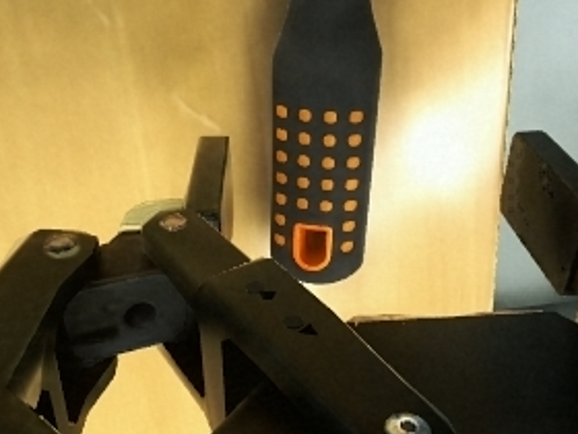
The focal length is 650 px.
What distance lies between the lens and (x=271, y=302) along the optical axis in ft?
0.284

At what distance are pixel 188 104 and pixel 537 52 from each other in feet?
0.958

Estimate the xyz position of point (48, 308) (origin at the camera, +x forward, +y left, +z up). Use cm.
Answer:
(9.2, 3.4, -1.3)

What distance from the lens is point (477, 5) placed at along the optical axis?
18.2cm

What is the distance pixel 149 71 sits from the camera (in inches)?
7.23

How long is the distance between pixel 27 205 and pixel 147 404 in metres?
0.091

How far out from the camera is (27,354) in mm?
84

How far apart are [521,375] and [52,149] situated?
0.504 ft

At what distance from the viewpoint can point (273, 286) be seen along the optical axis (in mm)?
90

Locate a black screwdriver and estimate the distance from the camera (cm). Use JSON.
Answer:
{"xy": [331, 71], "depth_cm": 15.8}

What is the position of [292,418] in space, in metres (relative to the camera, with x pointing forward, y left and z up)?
(0.079, 0.000, -0.025)

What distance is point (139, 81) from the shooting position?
185mm

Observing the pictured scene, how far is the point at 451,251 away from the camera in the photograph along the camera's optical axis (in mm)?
221

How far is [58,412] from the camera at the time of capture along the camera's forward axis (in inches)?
3.72

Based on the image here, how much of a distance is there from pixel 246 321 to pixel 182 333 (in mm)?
36
